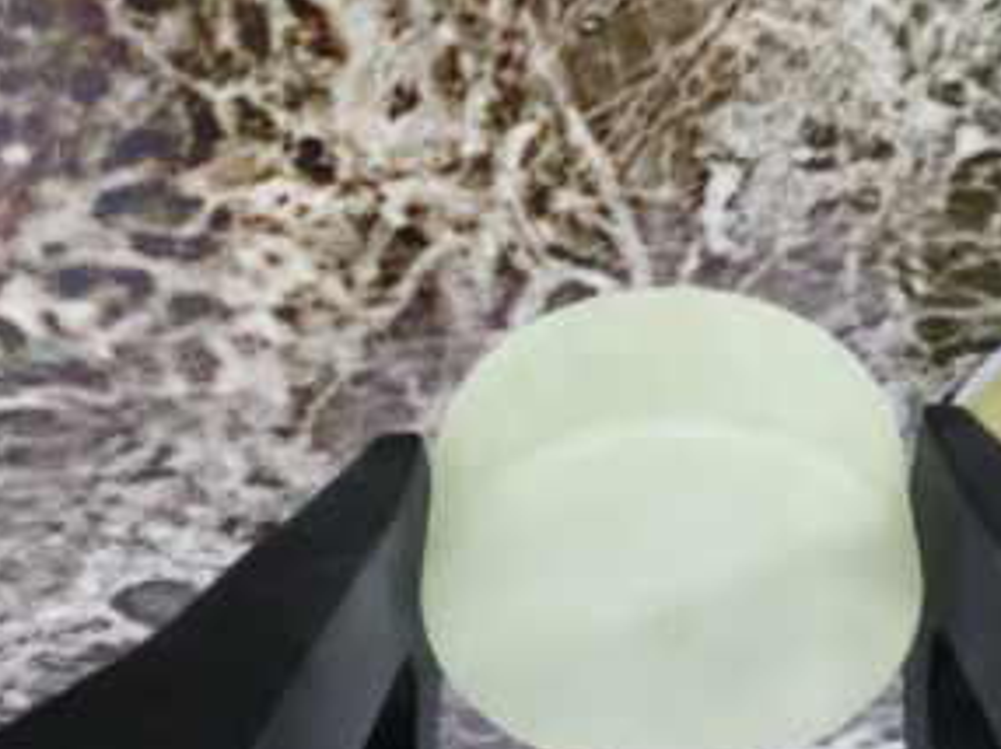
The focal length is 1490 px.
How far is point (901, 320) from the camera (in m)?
0.238
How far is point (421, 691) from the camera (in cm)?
9.0
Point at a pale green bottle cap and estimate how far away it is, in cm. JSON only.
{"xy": [572, 554], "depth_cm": 8.2}
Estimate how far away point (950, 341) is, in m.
0.241
